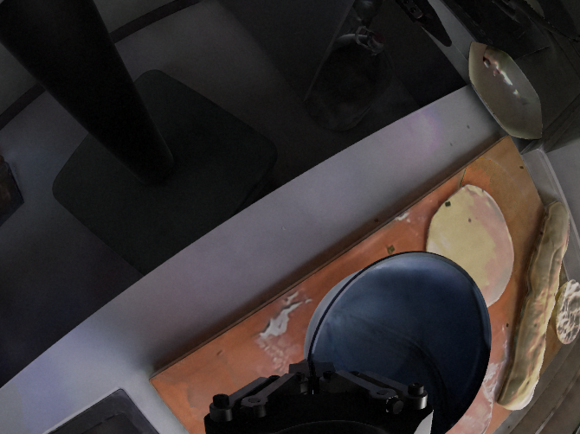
Is the long cream dough log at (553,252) within a radius of 100 centimeters around the gripper fingertips? Answer in JSON.

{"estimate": true}

